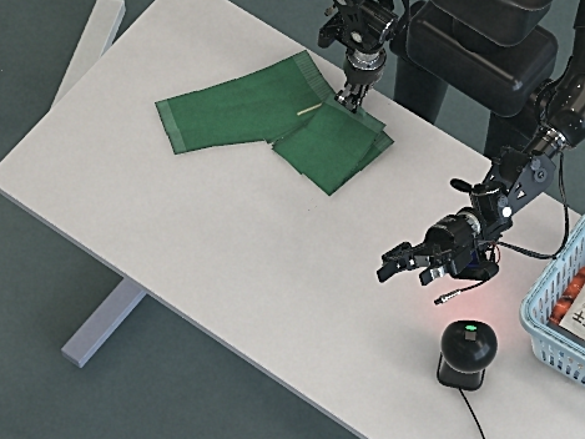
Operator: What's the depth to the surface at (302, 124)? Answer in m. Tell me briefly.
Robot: Approximately 3.61 metres.
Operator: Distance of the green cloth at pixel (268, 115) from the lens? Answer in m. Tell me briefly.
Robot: The depth is 3.62 metres.
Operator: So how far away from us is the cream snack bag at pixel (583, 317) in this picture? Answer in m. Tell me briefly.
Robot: About 3.35 metres from the camera.
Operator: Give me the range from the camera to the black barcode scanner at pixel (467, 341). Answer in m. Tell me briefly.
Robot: I'd estimate 3.23 metres.
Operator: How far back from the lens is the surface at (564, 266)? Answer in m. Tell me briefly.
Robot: Approximately 3.46 metres.
